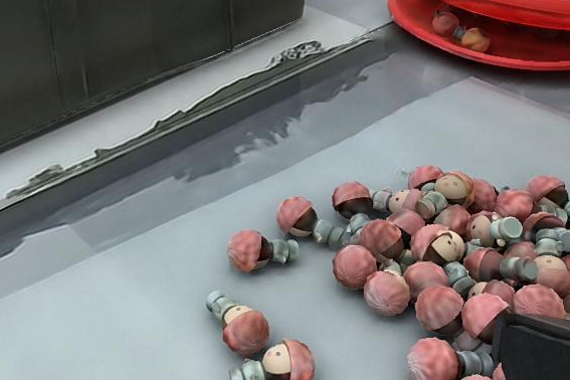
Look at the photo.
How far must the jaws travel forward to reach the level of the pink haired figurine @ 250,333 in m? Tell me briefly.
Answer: About 0.180 m, forward only.
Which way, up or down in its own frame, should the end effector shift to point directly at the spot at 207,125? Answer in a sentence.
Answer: For pointing at the spot at 207,125, the required vertical shift in the gripper's frame is down.
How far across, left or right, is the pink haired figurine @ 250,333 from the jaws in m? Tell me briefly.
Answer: Estimate: 0.031 m right.
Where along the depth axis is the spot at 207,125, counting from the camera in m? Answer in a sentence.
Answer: The camera is 0.453 m from the spot at 207,125.
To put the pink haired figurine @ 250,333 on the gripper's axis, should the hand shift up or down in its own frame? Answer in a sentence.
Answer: In the gripper's own frame, the vertical direction toward the pink haired figurine @ 250,333 is down.
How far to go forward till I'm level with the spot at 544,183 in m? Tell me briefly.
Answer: Roughly 0.259 m.
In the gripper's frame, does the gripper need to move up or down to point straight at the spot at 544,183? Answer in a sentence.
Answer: In the gripper frame, pointing straight at the spot at 544,183 requires the gripper to move down.
